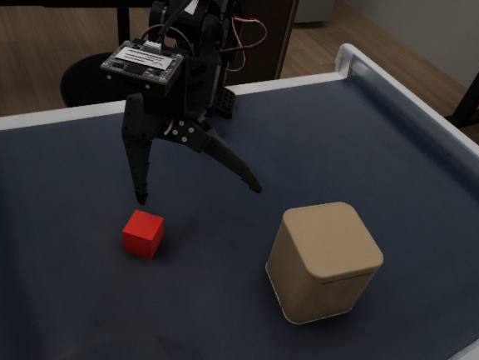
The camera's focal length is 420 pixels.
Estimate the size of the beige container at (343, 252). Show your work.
True size ≈ 11.1 cm
Edge pixels: (302, 207), (344, 313)
Apparent size = √((344 - 302)² + (313 - 207)²) = 114 px
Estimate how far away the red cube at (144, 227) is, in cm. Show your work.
True size ≈ 4.1 cm
Edge pixels: (136, 253), (149, 213)
Apparent size = √((149 - 136)² + (253 - 213)²) = 42 px
Depth = focal length · true size / apparent size = 420 · 4.1 / 42 = 41.0 cm
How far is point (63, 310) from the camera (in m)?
0.356
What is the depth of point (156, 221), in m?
0.404
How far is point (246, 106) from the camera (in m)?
0.627
